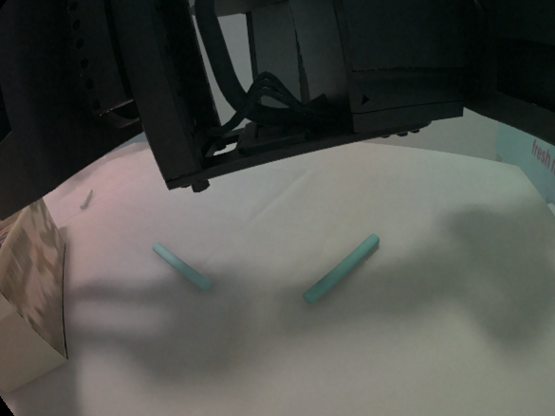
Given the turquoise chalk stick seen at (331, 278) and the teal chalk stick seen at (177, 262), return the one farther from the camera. the teal chalk stick
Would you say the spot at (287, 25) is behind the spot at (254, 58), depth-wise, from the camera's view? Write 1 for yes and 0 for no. 0
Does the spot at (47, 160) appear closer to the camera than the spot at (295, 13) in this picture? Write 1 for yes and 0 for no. 1
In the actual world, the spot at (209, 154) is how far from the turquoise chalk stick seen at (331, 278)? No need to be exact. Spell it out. ten centimetres
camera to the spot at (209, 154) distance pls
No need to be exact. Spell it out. eight centimetres
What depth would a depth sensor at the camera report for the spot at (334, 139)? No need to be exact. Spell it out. six centimetres
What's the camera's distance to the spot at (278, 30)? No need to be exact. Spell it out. forty-three centimetres
